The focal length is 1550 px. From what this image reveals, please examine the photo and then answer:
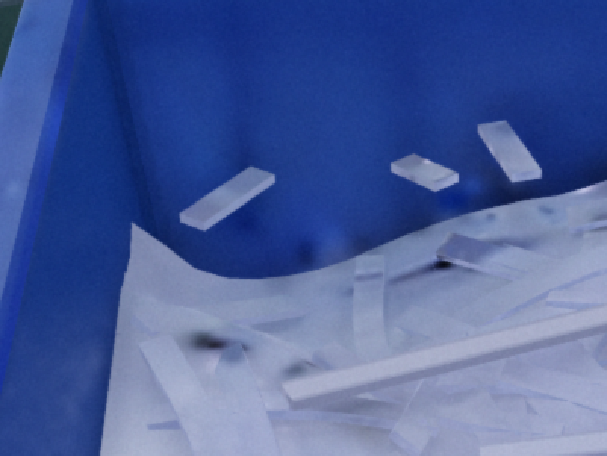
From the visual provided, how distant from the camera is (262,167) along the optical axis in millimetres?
236

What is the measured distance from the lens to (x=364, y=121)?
0.234 meters

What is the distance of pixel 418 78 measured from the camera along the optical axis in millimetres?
231

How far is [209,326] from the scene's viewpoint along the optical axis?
20.0 centimetres

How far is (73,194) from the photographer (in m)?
0.186

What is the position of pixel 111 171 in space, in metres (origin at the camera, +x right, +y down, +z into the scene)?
(-0.026, -0.008, 0.214)

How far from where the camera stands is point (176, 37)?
227mm

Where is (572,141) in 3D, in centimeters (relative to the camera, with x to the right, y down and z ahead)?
(4.1, -1.3, 23.6)

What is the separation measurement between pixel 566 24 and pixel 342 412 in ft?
0.253

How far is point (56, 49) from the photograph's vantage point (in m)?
0.199

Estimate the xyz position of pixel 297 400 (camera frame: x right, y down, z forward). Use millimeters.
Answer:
(-1, 20, 178)

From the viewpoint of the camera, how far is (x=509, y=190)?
9.41 inches

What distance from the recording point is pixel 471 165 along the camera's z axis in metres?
0.237
